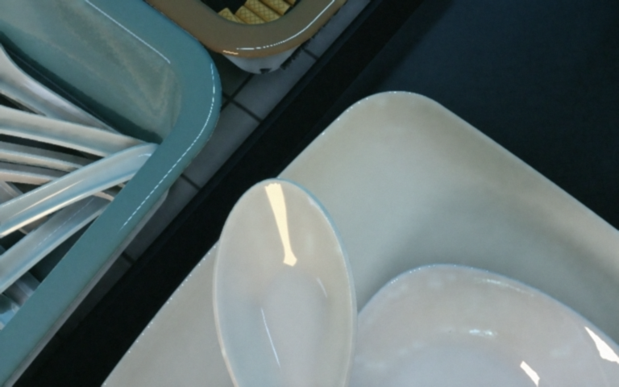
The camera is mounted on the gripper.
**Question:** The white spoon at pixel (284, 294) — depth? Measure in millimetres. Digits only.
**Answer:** 167

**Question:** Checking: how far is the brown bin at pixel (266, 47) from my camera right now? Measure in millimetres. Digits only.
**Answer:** 214

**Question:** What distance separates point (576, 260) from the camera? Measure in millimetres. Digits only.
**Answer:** 274

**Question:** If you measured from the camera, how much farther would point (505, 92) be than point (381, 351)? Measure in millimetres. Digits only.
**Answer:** 57

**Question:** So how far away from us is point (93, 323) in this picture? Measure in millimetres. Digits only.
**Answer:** 258

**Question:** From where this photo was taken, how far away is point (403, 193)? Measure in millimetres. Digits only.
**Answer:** 282

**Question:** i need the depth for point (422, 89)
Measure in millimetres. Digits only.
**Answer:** 307

